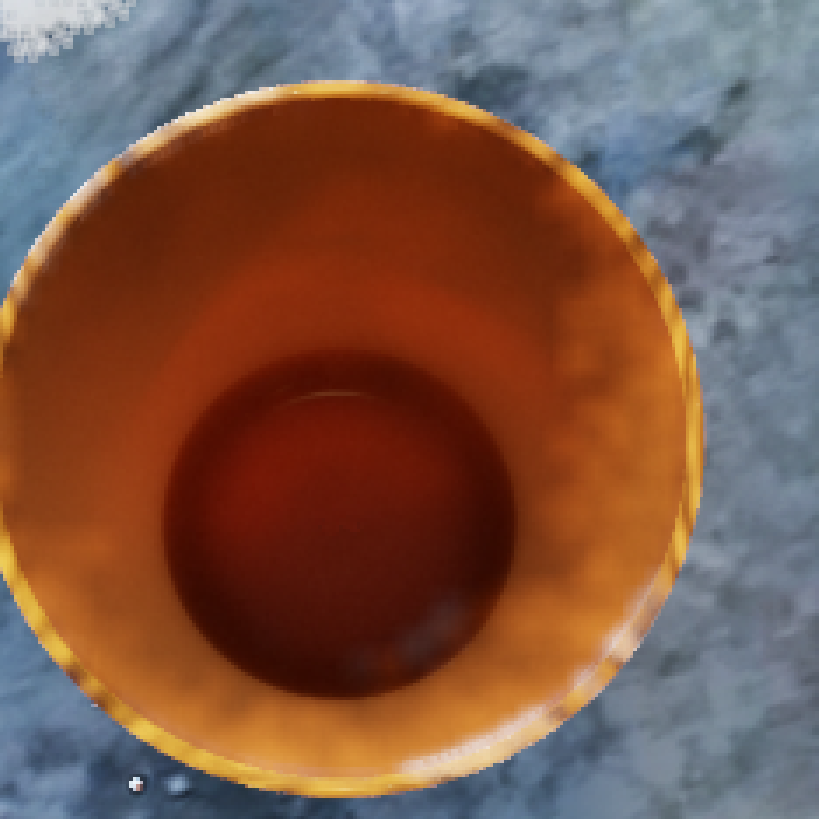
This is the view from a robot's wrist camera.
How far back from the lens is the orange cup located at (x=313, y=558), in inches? Its depth is about 9.6 inches.
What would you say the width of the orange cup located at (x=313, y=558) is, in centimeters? 7.7 centimeters, roughly.
